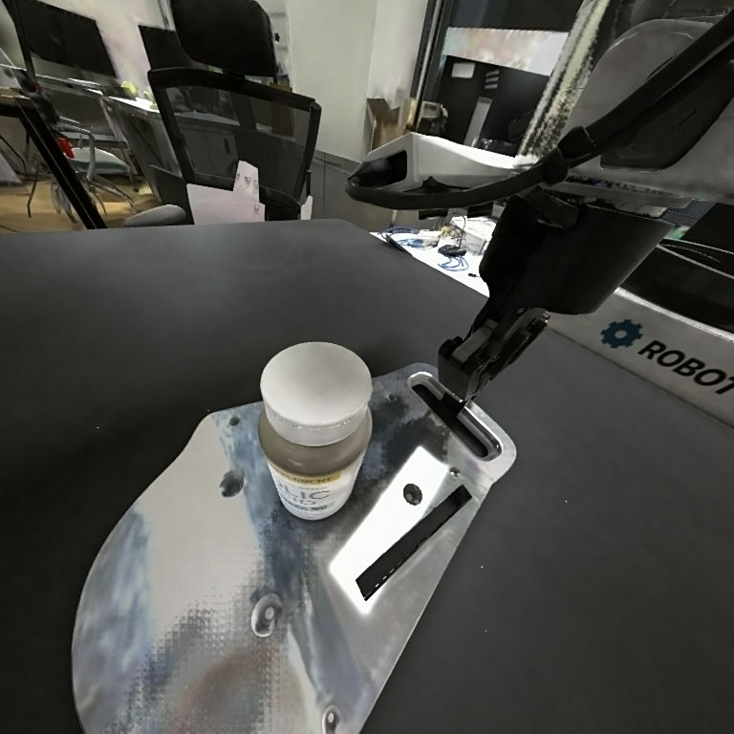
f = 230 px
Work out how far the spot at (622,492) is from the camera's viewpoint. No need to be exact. 8 in
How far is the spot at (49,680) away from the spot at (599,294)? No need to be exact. 13 in
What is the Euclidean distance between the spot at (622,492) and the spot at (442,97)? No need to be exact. 79 in
